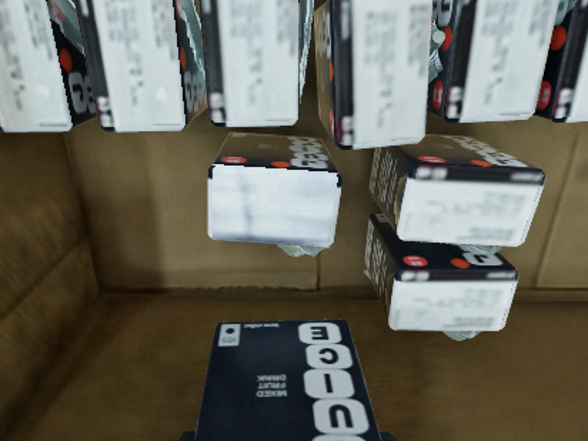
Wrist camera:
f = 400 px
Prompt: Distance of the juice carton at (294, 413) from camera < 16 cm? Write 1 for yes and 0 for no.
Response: 1

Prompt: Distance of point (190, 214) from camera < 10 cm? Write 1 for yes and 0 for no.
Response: 0

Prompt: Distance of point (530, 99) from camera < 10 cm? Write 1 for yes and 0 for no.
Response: 0

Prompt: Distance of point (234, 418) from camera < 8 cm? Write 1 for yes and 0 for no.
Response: 0

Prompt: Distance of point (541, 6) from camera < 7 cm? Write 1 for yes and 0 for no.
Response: 0

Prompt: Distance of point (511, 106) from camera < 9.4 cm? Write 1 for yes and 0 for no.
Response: 0

